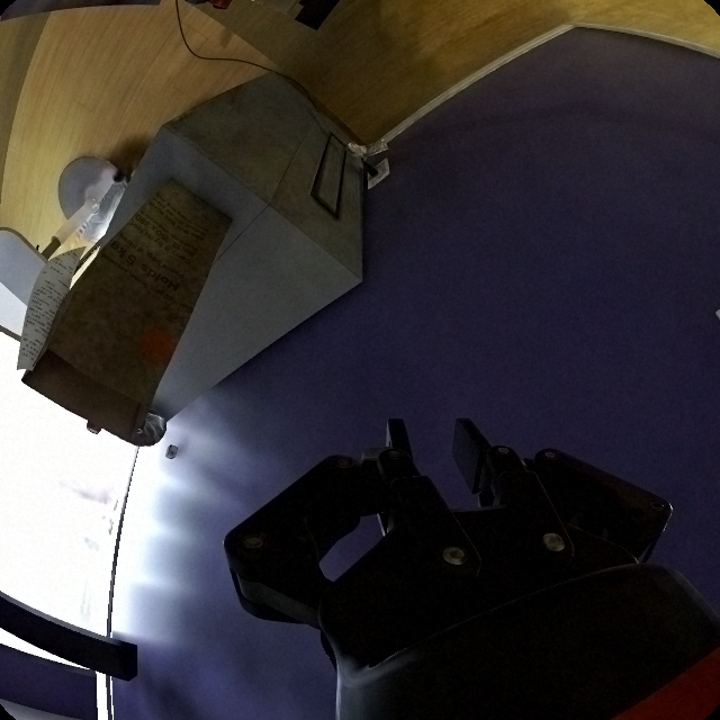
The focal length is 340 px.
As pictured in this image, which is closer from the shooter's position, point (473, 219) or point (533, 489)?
point (533, 489)

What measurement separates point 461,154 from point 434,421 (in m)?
0.590

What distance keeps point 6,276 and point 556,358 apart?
167.5cm

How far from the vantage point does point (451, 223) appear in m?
0.545

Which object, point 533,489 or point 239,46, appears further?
point 239,46

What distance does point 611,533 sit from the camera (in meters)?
0.077

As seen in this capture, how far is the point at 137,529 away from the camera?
3.472 ft

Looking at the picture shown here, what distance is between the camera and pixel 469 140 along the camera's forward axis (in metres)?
0.643

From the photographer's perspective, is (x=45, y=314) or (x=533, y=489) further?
(x=45, y=314)

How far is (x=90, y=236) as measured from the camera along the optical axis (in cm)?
130.4

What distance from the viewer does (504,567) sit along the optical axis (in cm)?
6.6

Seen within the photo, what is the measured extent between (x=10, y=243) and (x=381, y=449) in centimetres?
139.8

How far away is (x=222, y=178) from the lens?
18.17 inches

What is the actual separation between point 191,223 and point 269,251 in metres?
0.159

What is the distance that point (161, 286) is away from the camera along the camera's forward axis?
37.2 centimetres

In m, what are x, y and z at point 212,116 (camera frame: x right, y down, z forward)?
(-0.273, -0.450, 0.482)

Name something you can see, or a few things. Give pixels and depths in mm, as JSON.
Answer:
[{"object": "brown paper bag", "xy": [82, 347], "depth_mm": 271}]

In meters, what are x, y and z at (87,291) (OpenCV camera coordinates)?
(-0.298, -0.074, 0.288)
